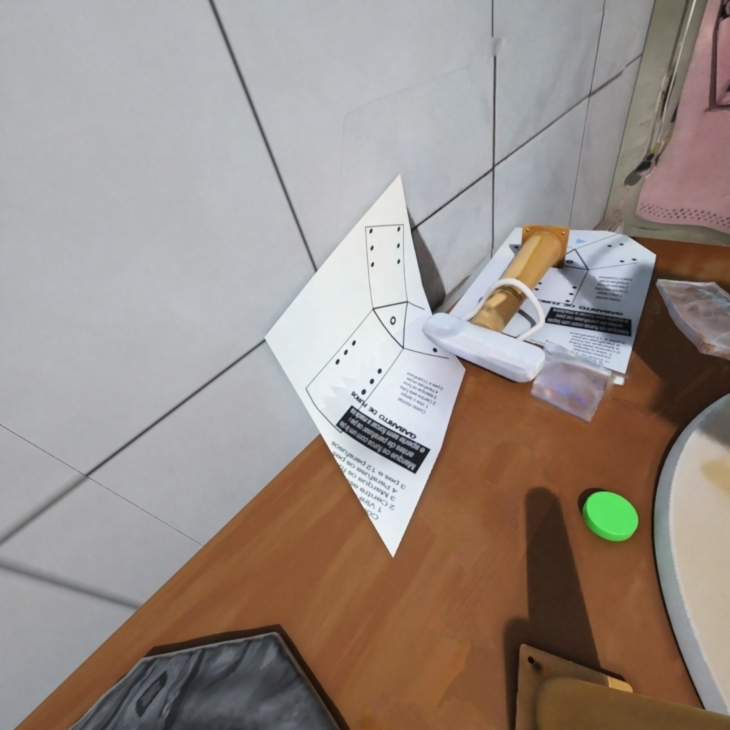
Is the green bottle cap at [621, 519] or the leaning paper sheet at [373, 433] the nearer one? Return JSON.
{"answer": "green bottle cap"}
the depth at the clear bag at [572, 376] in centimeters? Return JSON.
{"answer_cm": 34.3}
Distance of the clear bag at [572, 376] relative to the white elongated block at [488, 347] in centimeters? Return JSON.
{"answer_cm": 8.4}
the depth at pixel [137, 517] in centimeters? Return JSON.
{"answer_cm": 30.5}
Is the distance from the camera to the short tan leg at [532, 261] greater than the distance to pixel [417, 438]? Return JSON.
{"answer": true}
Of the white elongated block at [488, 347] and pixel [112, 122], which lies nearer to the camera? Return JSON.
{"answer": "pixel [112, 122]"}
Compute the depth difference, pixel [458, 403] minus pixel [675, 564]. [centimeters] Return JSON.
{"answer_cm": 14.9}
